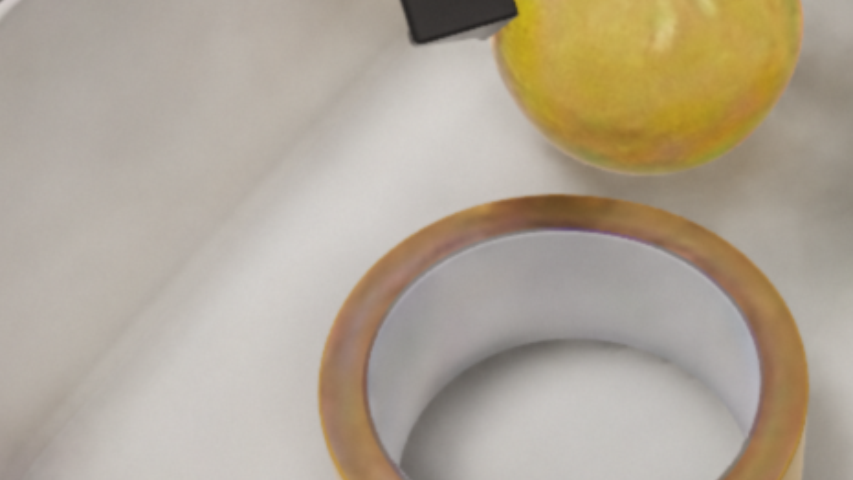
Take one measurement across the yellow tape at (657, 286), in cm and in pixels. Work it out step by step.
True size ≈ 9.3 cm
Opposite edges: (324, 436), (804, 436)
Size in the image = 804 - 324 = 480 px
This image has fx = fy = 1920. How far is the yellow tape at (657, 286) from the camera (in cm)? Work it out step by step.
Distance from the camera = focal length * true size / size in the image = 1920 * 9.3 / 480 = 37.2 cm
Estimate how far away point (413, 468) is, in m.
0.415
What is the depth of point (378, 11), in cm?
48.5
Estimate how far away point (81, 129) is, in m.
0.408
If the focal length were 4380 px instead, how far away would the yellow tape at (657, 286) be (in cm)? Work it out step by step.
Distance from the camera = focal length * true size / size in the image = 4380 * 9.3 / 480 = 84.9 cm
